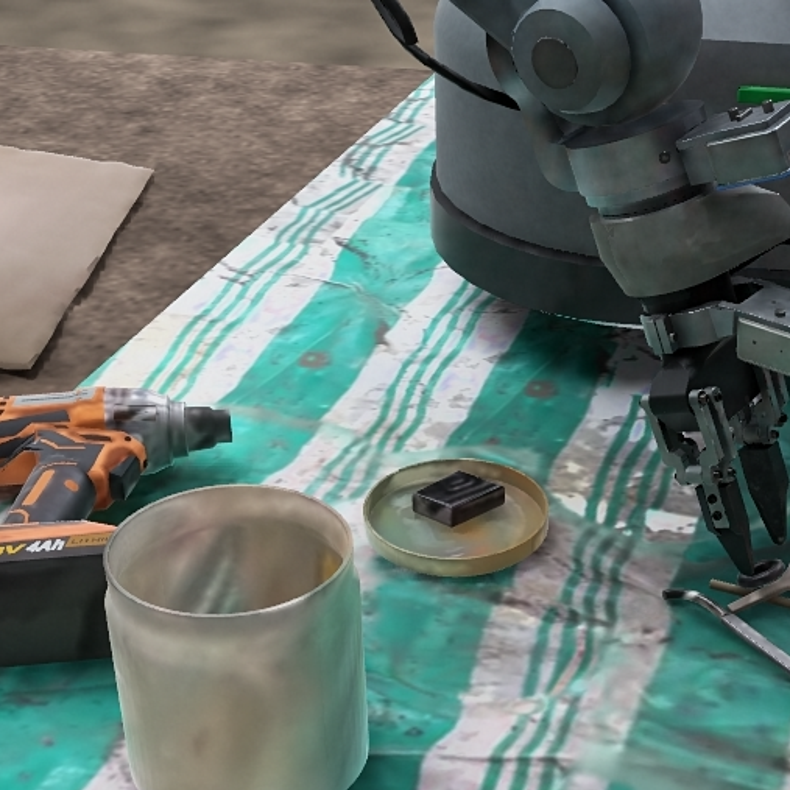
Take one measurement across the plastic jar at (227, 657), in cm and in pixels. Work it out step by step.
Actual span ≈ 11.4 cm
Edges: (114, 664), (364, 650)
Span in the image = √((364 − 114)² + (664 − 650)²) = 250 px
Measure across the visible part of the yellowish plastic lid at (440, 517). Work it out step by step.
Actual span ≈ 11.1 cm
Edges: (363, 517), (548, 517)
Span in the image = 548 − 363 = 185 px
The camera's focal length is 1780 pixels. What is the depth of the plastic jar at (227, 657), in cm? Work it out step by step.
Depth = focal length × actual span ÷ span in the image = 1780 × 11.4 ÷ 250 = 81.2 cm
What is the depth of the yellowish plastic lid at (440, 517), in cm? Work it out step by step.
Depth = focal length × actual span ÷ span in the image = 1780 × 11.1 ÷ 185 = 106.8 cm
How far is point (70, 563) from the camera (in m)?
0.915
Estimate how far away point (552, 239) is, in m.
1.167
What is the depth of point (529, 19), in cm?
86.9
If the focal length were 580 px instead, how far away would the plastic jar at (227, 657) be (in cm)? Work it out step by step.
Depth = focal length × actual span ÷ span in the image = 580 × 11.4 ÷ 250 = 26.4 cm
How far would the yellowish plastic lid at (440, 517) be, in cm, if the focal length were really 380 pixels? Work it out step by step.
Depth = focal length × actual span ÷ span in the image = 380 × 11.1 ÷ 185 = 22.8 cm
